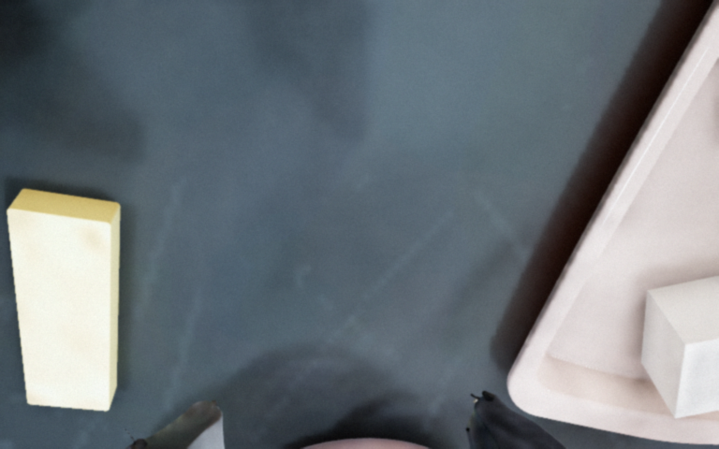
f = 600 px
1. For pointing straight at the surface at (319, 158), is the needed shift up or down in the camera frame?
up
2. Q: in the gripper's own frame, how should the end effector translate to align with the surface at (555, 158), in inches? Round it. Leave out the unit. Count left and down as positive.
(-2, -1)
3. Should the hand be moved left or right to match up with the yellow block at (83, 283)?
left
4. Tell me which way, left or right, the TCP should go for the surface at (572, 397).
right
